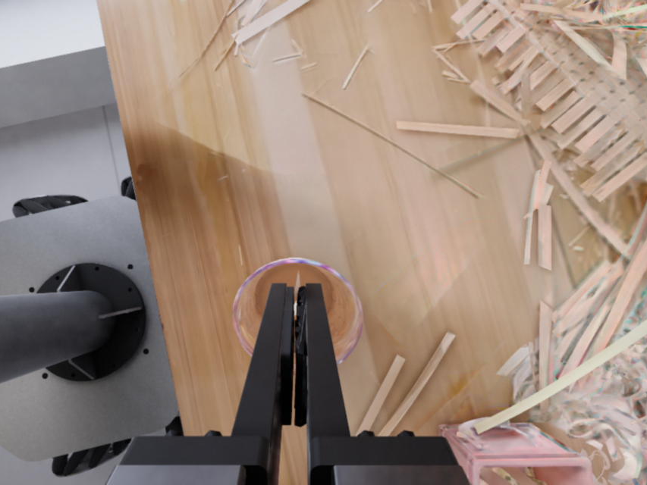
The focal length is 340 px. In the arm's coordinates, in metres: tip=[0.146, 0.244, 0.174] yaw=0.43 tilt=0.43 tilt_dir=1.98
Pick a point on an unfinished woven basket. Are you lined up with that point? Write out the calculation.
Unfinished woven basket: at (606, 6)
Going straight down, the gripper lands at: (297, 293)
Error right in the image ≈ 0.296 m
Error up in the image ≈ 0.274 m
Image right, in the arm's axes = (cos(yaw), sin(yaw)) = (cos(0.43), sin(0.43)) = (0.909, 0.417)
Image up, in the arm's axes = (-sin(yaw), cos(yaw)) = (-0.417, 0.909)
Move = error right * image right + error up * image up = 0.296 * (0.909, 0.417) + 0.274 * (-0.417, 0.909) = (0.155, 0.372) m
New position = tip + move = (0.146, 0.244) + (0.155, 0.372) = (0.301, 0.616) m
Distance to move = sqrt(0.155^2 + 0.372^2) = 0.403 m
Lined up (within 0.02 m)? 0.403 >= 0.02, so no
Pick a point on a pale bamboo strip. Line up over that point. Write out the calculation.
Pale bamboo strip: at (398, 362)
Going straight down, the gripper lands at: (297, 293)
Error right in the image ≈ 0.093 m
Error up in the image ≈ -0.065 m
Image right, in the arm's axes = (cos(yaw), sin(yaw)) = (cos(0.43), sin(0.43)) = (0.909, 0.417)
Image up, in the arm's axes = (-sin(yaw), cos(yaw)) = (-0.417, 0.909)
Move = error right * image right + error up * image up = 0.093 * (0.909, 0.417) + (-0.065) * (-0.417, 0.909) = (0.112, -0.020) m
New position = tip + move = (0.146, 0.244) + (0.112, -0.020) = (0.258, 0.224) m
Distance to move = sqrt(0.112^2 + (-0.020)^2) = 0.114 m
Lined up already (within 0.02 m)? 0.114 >= 0.02, so no
